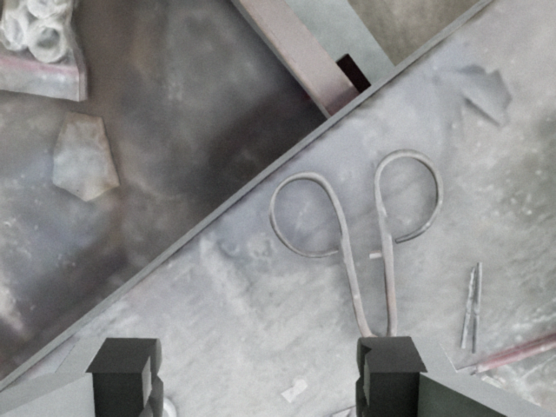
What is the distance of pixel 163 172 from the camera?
1.209ft

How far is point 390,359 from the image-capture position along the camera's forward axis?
110 mm

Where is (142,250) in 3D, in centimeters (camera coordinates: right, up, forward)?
(-8.0, -2.5, 37.9)

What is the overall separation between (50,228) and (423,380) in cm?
31.7

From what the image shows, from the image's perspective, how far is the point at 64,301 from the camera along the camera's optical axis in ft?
1.274

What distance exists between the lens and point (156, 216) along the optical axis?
374 mm

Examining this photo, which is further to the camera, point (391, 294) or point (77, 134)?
point (77, 134)

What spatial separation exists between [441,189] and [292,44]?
0.313ft

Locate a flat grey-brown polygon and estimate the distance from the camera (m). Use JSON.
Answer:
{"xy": [75, 156], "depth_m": 0.363}

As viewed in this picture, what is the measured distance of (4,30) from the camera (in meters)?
0.337

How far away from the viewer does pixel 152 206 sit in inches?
14.67

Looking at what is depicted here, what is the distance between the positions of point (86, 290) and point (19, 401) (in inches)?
11.90

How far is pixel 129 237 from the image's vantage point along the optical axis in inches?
14.85

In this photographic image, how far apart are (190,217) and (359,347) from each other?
0.863 ft

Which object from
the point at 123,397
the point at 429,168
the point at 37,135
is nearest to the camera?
the point at 123,397

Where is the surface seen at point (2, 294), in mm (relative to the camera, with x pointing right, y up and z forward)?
(-166, -52, 387)

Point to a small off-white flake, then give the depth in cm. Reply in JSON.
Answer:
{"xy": [289, 393], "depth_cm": 27.9}

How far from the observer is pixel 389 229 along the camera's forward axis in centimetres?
26.0

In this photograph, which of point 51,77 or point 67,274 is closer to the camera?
point 51,77
